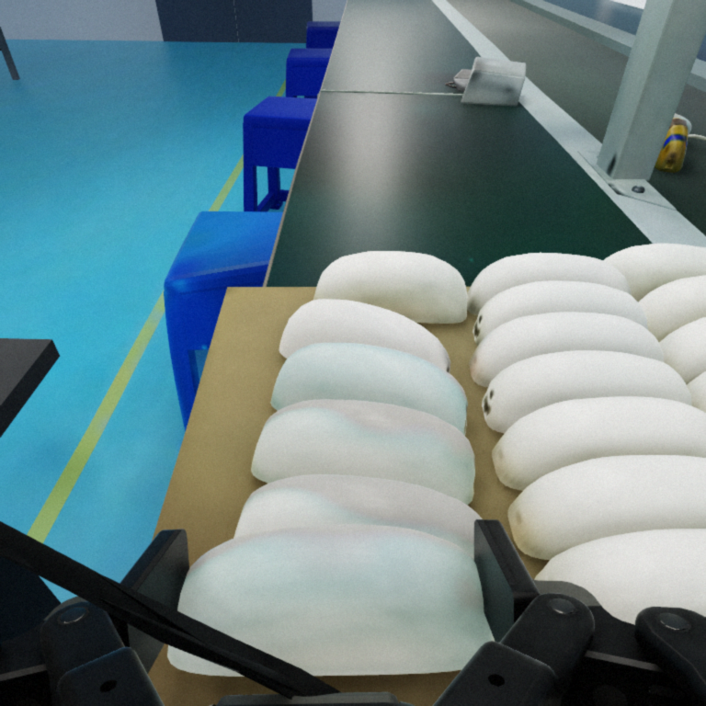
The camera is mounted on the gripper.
[request] Tell me which of pixel (244, 346) and the grey metal post at (633, 159) is more distant from the lens. Tell me briefly.
[reply] the grey metal post at (633, 159)
[request] I'm wondering how far pixel (543, 84) is from the grey metal post at (633, 159). Give it in millimeters. Tell me briefly.
[reply] Estimated: 494 mm.
[request] Which is nearer in depth, pixel (365, 613) or pixel (401, 429)? Tell me briefly.
[reply] Pixel (365, 613) is nearer the lens.
[request] camera to pixel (277, 404) distance pls
Give it in millimeters. Tell me briefly.
[reply] I'd say 245 mm.
[request] Does pixel (543, 84) or pixel (331, 360) sit farther from the camera? Tell me briefly.
[reply] Pixel (543, 84), it's more distant.
[request] From the camera, how far is pixel (661, 430) in millimeters? Tell me briefly.
[reply] That's 196 mm.
